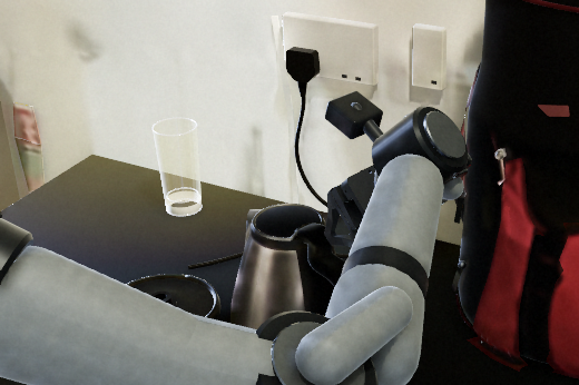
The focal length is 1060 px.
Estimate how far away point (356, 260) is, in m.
0.754
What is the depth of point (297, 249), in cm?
116.4
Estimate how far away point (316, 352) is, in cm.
63.4
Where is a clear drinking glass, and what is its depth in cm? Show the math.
Position in the image: (168, 145)
Edges: (174, 118), (180, 215)
Size in pixels = √((180 - 174)² + (215 - 118)²) = 97 px
True size ≈ 14.9 cm
Distance from the camera = focal length × true size / size in pixels = 1060 × 14.9 / 97 = 162.8 cm
